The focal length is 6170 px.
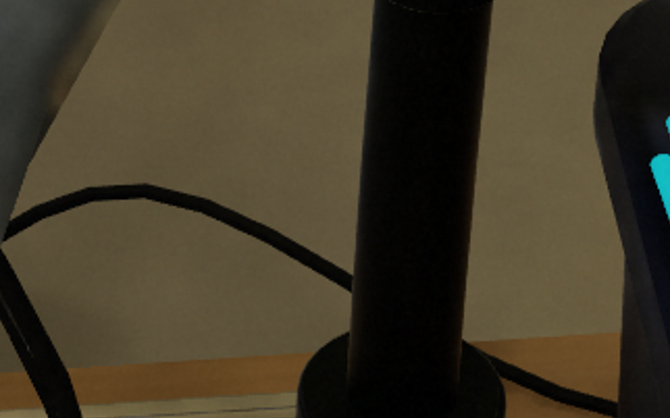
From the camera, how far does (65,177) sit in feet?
9.34

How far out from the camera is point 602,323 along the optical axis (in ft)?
9.19

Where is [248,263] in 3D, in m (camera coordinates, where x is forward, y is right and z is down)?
(2.814, -0.039, 0.025)

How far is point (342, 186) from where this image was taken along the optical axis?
112.39 inches

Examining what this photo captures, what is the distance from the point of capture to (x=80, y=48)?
46.72 inches

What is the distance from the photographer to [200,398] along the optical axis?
159.1 cm

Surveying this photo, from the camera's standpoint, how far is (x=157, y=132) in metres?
2.87

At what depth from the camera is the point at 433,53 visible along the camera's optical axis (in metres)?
1.48

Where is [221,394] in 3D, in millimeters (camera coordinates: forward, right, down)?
(1647, -30, 49)

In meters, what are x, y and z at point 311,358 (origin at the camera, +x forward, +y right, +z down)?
(1.586, -0.006, 0.039)

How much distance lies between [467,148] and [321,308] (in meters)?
1.29

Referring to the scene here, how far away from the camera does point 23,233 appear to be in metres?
2.82

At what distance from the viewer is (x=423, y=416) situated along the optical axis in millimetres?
1565

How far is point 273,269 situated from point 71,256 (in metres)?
0.09
